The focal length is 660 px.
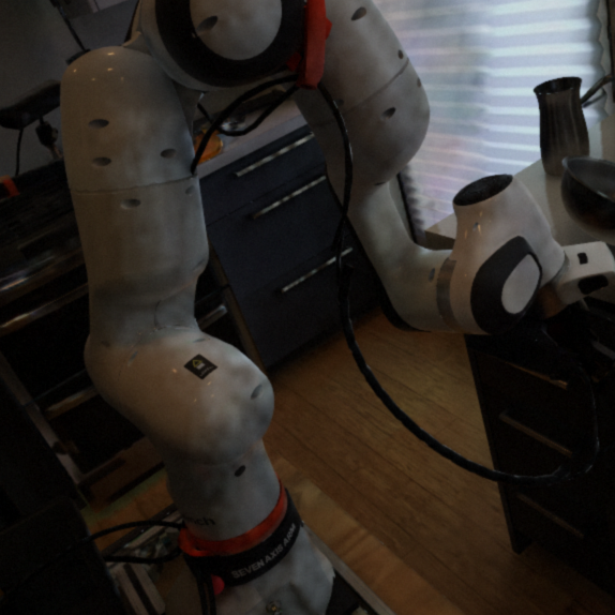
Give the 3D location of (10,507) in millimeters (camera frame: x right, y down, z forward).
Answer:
(-390, 262, 865)

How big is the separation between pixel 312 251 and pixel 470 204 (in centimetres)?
175.2

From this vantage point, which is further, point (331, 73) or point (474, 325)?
point (474, 325)

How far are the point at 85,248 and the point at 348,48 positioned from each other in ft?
0.921

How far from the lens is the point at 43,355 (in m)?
1.938

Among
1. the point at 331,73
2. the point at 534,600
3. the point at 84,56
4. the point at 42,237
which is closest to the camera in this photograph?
the point at 84,56

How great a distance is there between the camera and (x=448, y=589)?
5.316ft

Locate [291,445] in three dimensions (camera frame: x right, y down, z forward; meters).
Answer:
(-0.053, 0.467, 2.247)

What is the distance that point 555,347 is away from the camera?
0.744 metres

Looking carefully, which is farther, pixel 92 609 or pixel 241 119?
pixel 241 119

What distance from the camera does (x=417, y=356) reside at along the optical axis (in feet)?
8.044

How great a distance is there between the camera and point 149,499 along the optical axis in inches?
87.93

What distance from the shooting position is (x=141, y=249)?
0.550 meters

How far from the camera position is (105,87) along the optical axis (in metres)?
0.514

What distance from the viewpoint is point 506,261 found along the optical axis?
27.34 inches

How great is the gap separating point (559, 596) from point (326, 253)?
140.5 centimetres

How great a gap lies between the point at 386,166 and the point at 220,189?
64.14 inches
